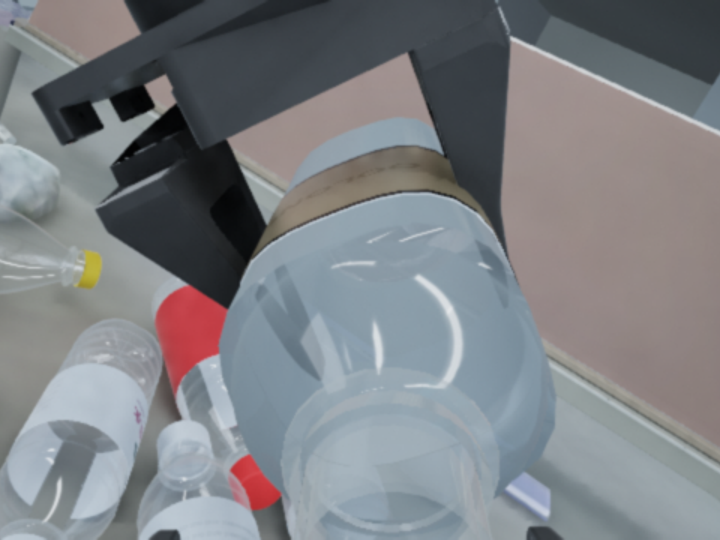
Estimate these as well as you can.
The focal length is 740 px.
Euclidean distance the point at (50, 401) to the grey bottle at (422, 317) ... 0.306 m.
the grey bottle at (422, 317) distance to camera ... 0.123 m.
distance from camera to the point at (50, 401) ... 0.371 m.
